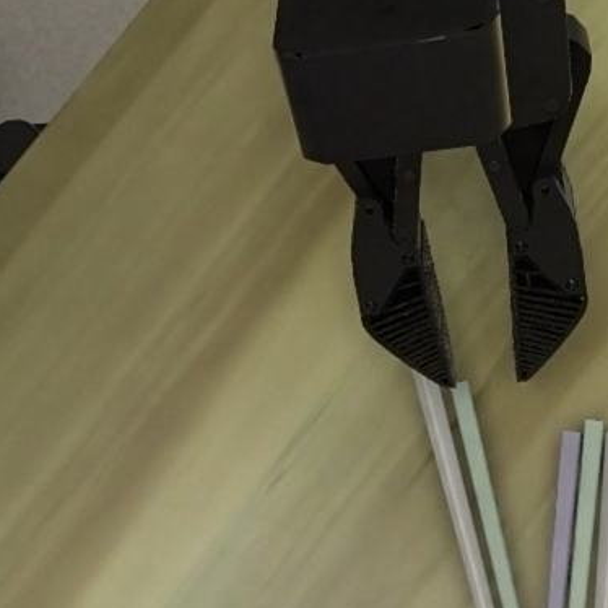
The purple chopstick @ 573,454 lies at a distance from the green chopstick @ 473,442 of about 4 centimetres.
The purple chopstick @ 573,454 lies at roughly 48 centimetres from the camera.
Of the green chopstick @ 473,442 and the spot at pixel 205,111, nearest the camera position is the green chopstick @ 473,442.
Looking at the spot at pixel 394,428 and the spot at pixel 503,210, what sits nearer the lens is the spot at pixel 503,210.
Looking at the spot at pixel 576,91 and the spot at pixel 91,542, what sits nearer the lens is the spot at pixel 576,91.
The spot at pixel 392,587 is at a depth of 49 centimetres.
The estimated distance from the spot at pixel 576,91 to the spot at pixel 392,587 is 22 centimetres.
